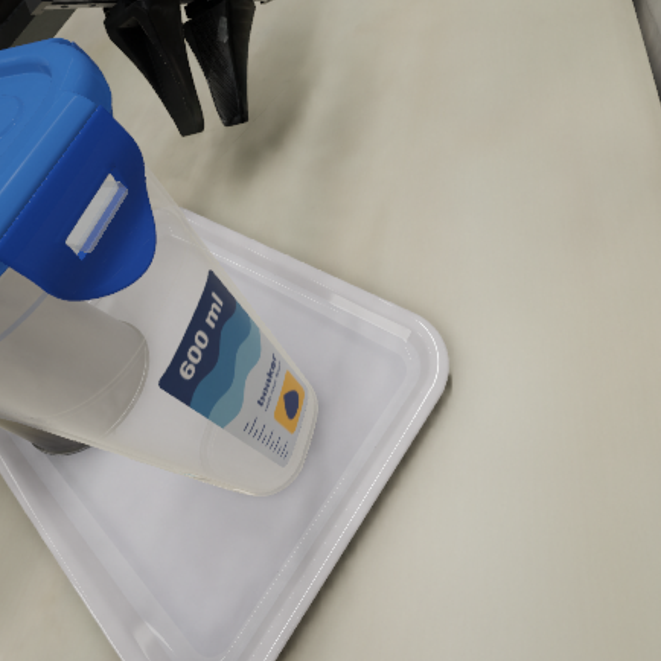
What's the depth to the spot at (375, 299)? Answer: About 9.3 inches.
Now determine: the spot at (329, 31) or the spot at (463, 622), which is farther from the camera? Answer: The spot at (329, 31).
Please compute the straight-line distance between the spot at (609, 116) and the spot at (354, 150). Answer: About 6.1 inches.
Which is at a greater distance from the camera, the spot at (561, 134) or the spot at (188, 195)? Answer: The spot at (188, 195).
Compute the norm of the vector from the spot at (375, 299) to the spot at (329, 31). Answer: About 12.2 inches.
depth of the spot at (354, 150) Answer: About 12.5 inches.
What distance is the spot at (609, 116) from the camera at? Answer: About 10.4 inches.
